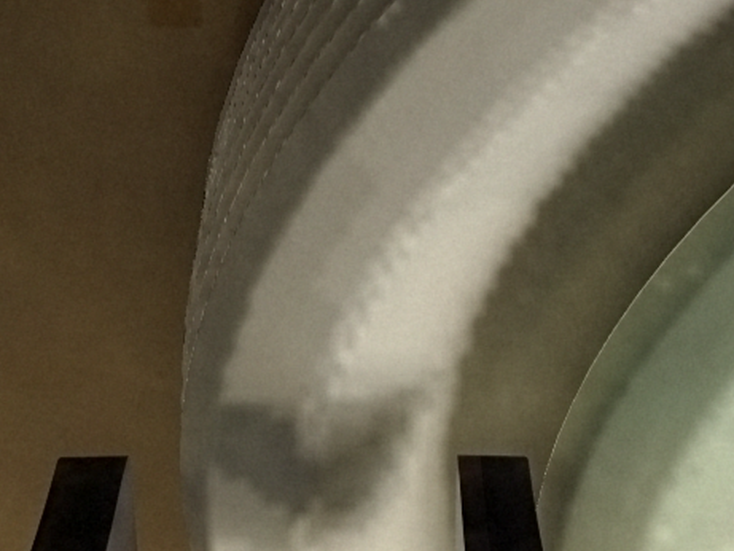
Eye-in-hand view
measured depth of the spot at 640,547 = 7in
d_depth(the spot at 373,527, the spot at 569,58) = 2in
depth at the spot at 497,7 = 5in
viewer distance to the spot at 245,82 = 6in
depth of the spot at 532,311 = 7in
